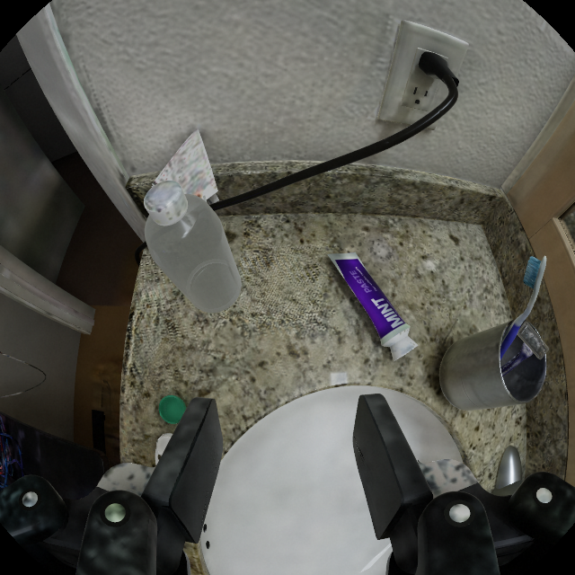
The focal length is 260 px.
Query: how far forward must the claw go to be level with the small green cap at (x=175, y=405)
Answer in centimetres. A rough figure will do. Tell me briefly.
Result: I'd say 15 cm.
Query: Check whether the translucent bottle at (x=197, y=275) sits less than 9 cm away from the jaw tips. Yes or no?
Result: No
Query: Move the end effector until it points at the black power cord at (x=313, y=171) — how far in each direction, sideways and vertical in centimetres? A rough figure will do. Tell me briefly.
Result: The move is 2 cm to the right and 10 cm up.
Query: Say which of the spot at pixel (x=507, y=314) and the spot at pixel (x=317, y=257) is closer to the gripper's fingertips. Tell me briefly.
Result: The spot at pixel (x=317, y=257) sits closer.
Query: The gripper must shift which way to line up with the small green cap at (x=175, y=405), left or right? Tell me briefly.
Result: My answer: left.
Query: sideways offset the spot at pixel (x=269, y=299) vs gripper
Answer in centimetres. A rough figure will do. Tell me briefly.
Result: It's 2 cm to the left.
Query: How far past the fingertips, in the pointing direction, is the black power cord at (x=313, y=171) in centimetres? A rough figure will do. Tell me briefly.
Result: 14 cm forward.
